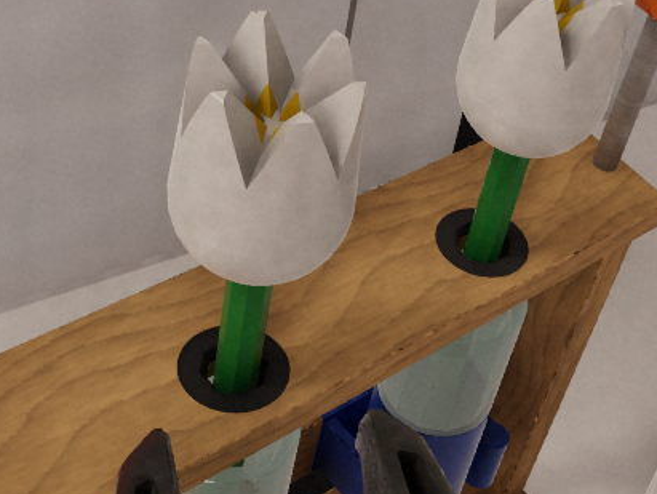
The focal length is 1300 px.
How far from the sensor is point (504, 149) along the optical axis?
0.770 ft

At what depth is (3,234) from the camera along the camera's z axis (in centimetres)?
55.0

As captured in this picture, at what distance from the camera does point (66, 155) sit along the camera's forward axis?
1.763 ft

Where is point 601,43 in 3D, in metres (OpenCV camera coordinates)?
(0.046, -0.034, 0.216)

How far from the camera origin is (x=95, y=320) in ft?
0.790

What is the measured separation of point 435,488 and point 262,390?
0.163 ft

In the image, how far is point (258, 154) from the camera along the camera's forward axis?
0.191m

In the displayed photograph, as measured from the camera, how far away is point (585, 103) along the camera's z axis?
22.4 cm

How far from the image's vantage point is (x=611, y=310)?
2.024ft

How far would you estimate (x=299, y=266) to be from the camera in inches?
7.82

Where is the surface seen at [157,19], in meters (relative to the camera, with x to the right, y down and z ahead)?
(-0.065, -0.088, 0.513)

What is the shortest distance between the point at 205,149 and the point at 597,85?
0.246ft

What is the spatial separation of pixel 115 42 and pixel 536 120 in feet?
1.027

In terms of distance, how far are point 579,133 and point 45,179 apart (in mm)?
349

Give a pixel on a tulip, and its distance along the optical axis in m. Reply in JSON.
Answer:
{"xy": [282, 154], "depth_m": 0.182}
